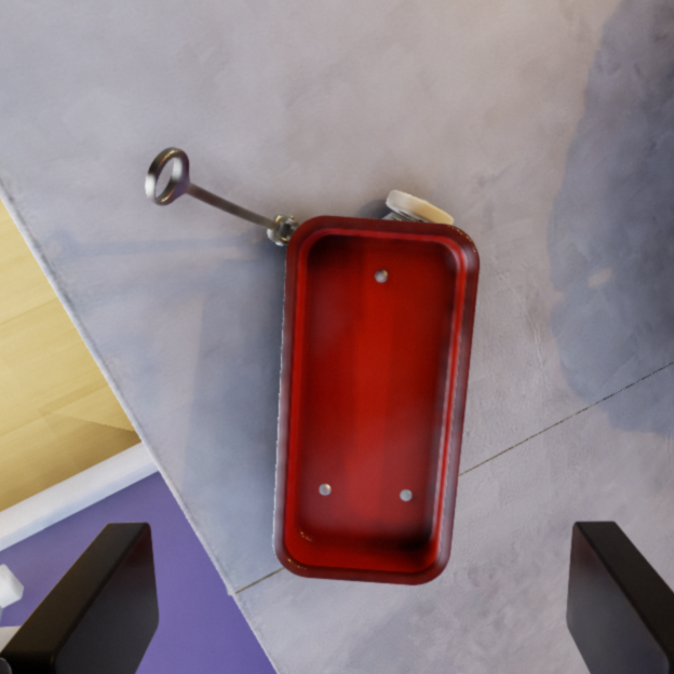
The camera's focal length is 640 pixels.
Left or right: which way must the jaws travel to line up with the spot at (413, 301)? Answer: Hmm, right.
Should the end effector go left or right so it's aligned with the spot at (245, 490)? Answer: Left, that's it.
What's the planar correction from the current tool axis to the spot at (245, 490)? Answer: In the tool frame, pointing the fingers straight at the spot at (245, 490) calls for a shift of 4.0 centimeters left and 2.9 centimeters down.
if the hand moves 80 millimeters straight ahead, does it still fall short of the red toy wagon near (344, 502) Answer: No
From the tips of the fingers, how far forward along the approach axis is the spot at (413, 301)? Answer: 7.1 centimeters forward.
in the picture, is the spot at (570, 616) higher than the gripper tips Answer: No.
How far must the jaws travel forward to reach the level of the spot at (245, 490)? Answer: About 8.8 centimeters, forward only.
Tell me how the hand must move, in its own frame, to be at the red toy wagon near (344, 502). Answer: Shift 0.6 centimeters left, 2.3 centimeters down and 6.7 centimeters forward.
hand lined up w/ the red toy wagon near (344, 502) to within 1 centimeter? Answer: No
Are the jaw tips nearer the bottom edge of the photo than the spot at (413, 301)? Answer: Yes.
